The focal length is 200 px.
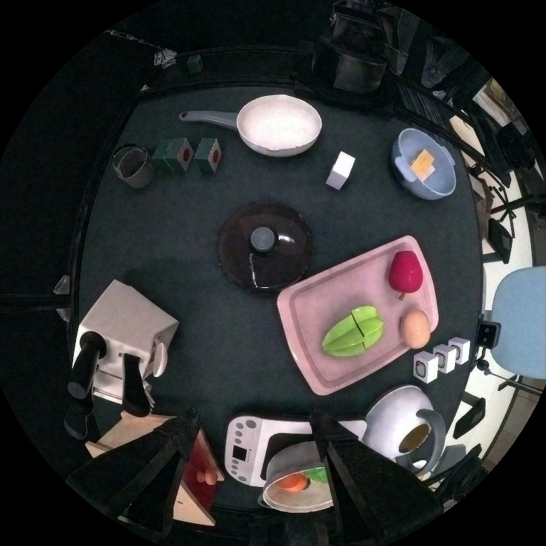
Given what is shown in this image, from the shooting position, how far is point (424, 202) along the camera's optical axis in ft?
0.827

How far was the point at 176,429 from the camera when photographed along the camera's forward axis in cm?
6.6

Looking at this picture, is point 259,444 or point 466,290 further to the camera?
point 466,290

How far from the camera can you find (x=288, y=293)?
0.225m

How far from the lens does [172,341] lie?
0.230 metres

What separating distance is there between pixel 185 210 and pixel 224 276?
0.104m

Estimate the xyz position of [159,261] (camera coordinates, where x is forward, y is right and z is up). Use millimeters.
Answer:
(237, -148, 15)

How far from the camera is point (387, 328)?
0.235m

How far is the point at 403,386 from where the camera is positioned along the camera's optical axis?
0.222 meters

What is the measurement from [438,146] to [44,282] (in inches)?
25.96

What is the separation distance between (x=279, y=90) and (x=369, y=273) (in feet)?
1.139

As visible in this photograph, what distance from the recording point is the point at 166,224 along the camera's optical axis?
240 mm

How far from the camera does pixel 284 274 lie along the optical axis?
0.220m

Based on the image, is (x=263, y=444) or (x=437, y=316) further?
(x=437, y=316)

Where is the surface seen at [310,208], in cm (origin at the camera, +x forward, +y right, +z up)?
(24.6, 4.7, 8.1)

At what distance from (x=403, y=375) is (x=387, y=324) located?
9.4cm
